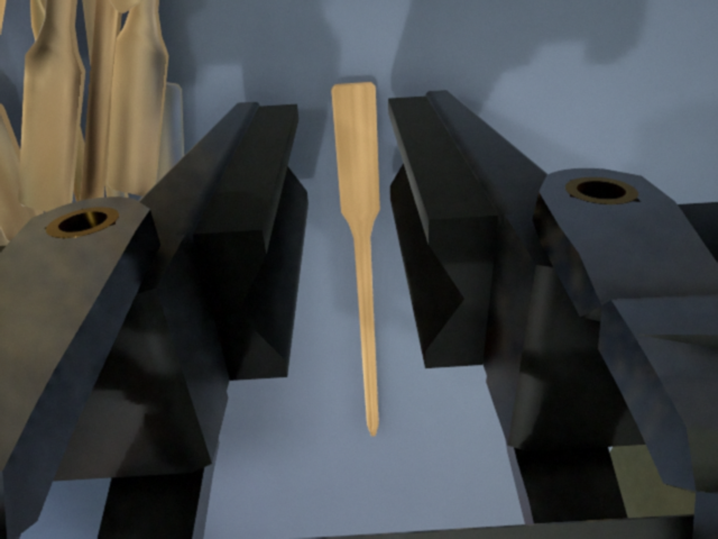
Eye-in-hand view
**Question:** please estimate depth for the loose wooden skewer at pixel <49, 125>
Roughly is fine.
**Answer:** About 9 centimeters from the camera.

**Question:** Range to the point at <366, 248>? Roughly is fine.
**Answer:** Somewhere near 12 centimeters.

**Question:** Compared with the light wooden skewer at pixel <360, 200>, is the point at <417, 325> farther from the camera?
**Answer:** no

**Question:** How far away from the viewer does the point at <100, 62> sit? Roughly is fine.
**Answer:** Estimated at 9 centimeters.

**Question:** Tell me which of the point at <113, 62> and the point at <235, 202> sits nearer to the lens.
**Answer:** It looks like the point at <235, 202> is nearer.

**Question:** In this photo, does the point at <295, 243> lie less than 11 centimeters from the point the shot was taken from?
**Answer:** yes

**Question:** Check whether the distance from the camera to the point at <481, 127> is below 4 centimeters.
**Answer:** no

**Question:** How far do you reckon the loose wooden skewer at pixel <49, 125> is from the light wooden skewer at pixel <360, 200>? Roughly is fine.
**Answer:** Roughly 6 centimeters in a straight line.

